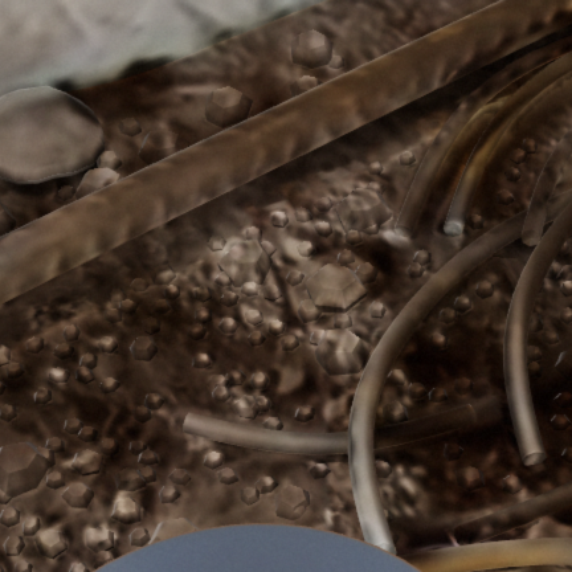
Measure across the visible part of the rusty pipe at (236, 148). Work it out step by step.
Actual size ≈ 1.9 cm
Edges: (226, 128), (251, 179)
Size in pixels = sqrt((251 - 226)^2 + (179 - 128)^2) = 57 px
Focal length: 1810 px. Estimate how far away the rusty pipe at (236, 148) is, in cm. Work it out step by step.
Distance from the camera = focal length * actual size / size in pixels = 1810 * 1.9 / 57 = 60.3 cm
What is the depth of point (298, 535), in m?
0.41
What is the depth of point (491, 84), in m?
0.65
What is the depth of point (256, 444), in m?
0.54
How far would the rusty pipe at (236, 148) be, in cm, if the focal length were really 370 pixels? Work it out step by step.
Distance from the camera = focal length * actual size / size in pixels = 370 * 1.9 / 57 = 12.3 cm
